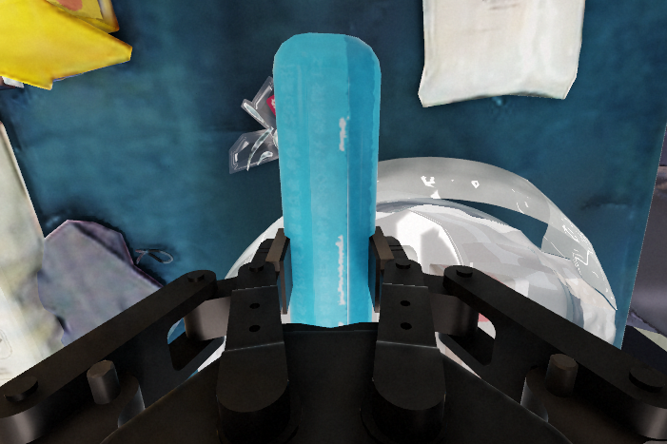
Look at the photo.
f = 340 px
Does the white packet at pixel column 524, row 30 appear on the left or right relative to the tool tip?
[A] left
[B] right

B

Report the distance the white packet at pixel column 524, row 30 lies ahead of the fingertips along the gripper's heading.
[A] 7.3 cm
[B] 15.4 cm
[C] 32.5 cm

B

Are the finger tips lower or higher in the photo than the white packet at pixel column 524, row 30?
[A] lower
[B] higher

A

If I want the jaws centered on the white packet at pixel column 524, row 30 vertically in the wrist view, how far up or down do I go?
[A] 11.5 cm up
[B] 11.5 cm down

A

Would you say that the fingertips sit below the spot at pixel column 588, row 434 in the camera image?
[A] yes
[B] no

B

